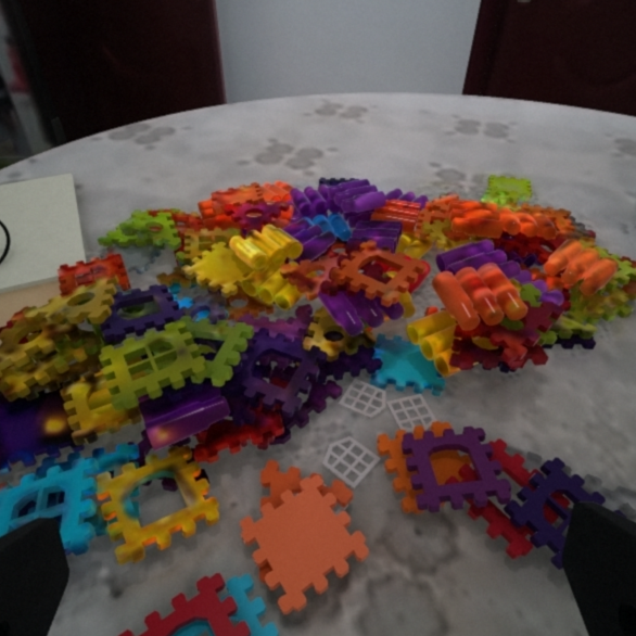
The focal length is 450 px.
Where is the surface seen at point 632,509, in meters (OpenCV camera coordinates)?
(0.161, 0.098, 0.228)

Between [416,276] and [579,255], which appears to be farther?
[579,255]

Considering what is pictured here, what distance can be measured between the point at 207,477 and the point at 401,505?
102mm

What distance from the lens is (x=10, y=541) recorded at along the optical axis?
0.068 metres

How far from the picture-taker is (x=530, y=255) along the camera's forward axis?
0.394 m

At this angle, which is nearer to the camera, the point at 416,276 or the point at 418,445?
the point at 418,445

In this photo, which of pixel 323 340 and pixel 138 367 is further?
pixel 323 340

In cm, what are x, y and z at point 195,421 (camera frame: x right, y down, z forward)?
(-6.2, 5.2, 22.8)

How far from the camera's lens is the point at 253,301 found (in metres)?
0.354

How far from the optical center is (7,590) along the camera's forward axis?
0.065 meters

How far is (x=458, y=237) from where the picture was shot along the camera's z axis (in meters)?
0.399

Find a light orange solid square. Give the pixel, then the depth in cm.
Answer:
[307, 554], 20.2 cm

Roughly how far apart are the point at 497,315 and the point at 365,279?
0.083 m

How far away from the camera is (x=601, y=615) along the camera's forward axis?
0.068 meters

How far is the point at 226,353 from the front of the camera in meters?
0.248

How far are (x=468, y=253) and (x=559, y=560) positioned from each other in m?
0.198

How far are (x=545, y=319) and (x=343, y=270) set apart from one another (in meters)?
0.128

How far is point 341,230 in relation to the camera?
41.5 cm
